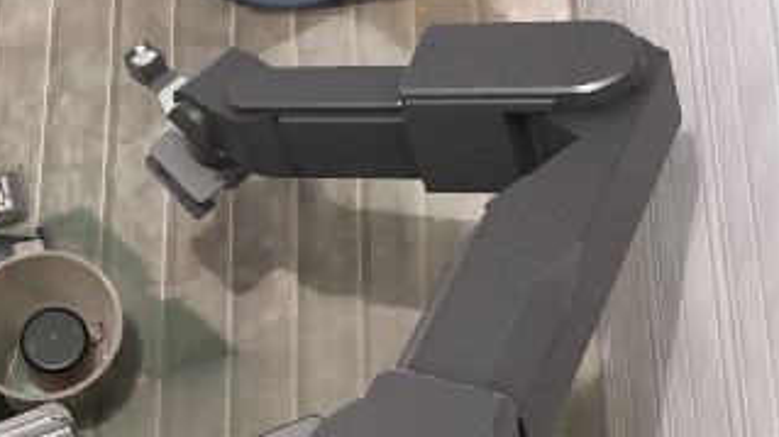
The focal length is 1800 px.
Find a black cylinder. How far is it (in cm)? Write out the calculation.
Location: (42, 343)
Endpoints: (29, 370), (80, 314)
Apparent size = sqrt((80 - 29)**2 + (370 - 314)**2) = 76 px
Physical size ~ 6.9 cm
Distance = focal length * physical size / apparent size = 1800 * 6.9 / 76 = 163.4 cm
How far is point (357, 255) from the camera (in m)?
1.801
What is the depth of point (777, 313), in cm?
119.3
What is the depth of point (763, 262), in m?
1.228
